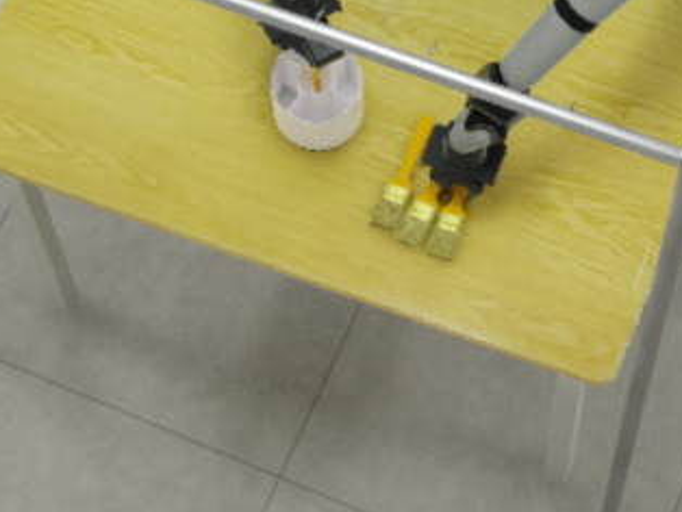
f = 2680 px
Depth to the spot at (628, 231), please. It's 3.63 m away.
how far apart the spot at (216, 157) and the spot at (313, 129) Just about 0.16 m.
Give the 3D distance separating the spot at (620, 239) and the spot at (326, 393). Around 0.85 m, point to point.
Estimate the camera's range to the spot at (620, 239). 3.62 m, roughly.
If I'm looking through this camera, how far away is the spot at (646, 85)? Estimated at 3.70 m.
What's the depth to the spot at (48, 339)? The depth is 4.38 m.
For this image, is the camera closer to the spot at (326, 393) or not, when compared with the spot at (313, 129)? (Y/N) N
